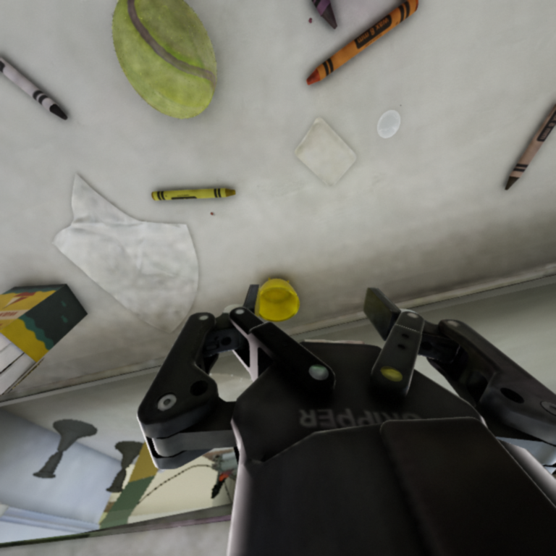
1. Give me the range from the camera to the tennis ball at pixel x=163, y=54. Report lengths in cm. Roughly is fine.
13 cm
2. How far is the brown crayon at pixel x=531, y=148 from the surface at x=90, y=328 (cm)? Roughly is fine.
61 cm
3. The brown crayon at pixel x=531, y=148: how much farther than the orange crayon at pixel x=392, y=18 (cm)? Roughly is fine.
5 cm
